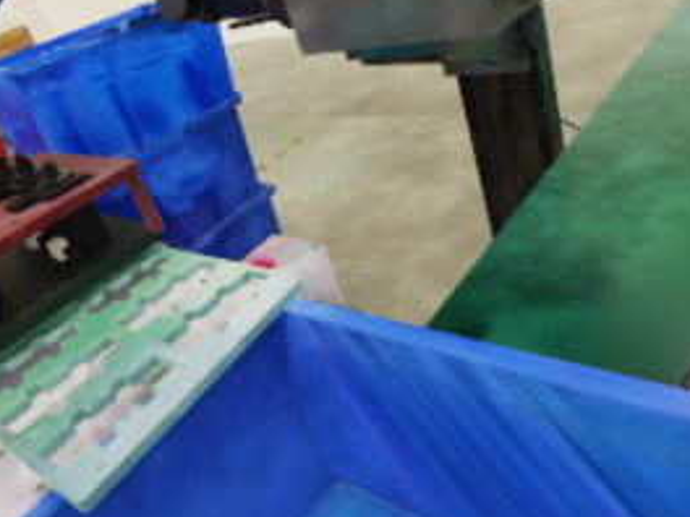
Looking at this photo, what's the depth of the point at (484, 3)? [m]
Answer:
0.585
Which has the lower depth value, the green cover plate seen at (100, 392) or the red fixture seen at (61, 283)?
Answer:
green cover plate
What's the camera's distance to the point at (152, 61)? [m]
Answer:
1.113
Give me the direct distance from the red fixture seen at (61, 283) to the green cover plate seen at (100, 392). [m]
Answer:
0.136
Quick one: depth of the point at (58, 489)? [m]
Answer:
0.333
